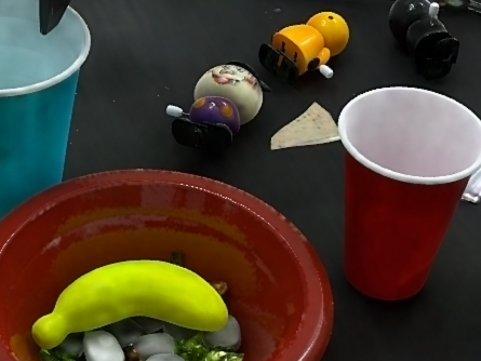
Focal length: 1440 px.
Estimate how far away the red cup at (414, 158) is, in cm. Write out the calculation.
True size ≈ 10.9 cm
Opposite edges: (412, 87), (420, 290)
Size in pixels = sqrt((420 - 412)^2 + (290 - 87)^2) = 203 px
Depth = focal length * true size / size in pixels = 1440 * 10.9 / 203 = 77.3 cm
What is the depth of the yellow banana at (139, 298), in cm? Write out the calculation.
True size ≈ 8.1 cm
Opposite edges: (54, 308), (216, 290)
Size in pixels = sqrt((216 - 54)^2 + (308 - 290)^2) = 163 px
Depth = focal length * true size / size in pixels = 1440 * 8.1 / 163 = 71.6 cm
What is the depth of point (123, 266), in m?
0.715
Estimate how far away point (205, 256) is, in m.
0.755
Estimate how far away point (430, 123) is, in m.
0.761
